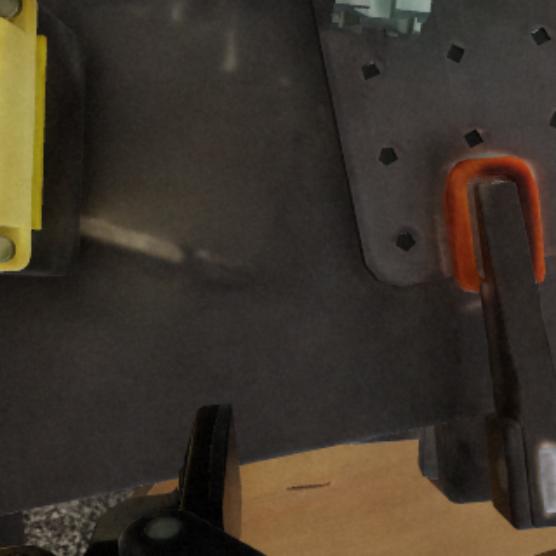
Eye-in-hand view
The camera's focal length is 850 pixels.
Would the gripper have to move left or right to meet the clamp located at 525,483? Right
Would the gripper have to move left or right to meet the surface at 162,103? Left
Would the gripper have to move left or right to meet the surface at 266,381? Left
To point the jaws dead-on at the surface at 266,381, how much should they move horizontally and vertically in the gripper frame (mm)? 37 millimeters left, 31 millimeters down
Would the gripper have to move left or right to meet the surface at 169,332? Left
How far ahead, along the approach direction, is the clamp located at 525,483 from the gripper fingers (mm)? 31 millimeters
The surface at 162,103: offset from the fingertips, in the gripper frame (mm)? 67 millimeters left, 49 millimeters up, 110 millimeters forward
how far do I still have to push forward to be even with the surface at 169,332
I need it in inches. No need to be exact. 3 inches
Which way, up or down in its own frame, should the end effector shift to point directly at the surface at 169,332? Down
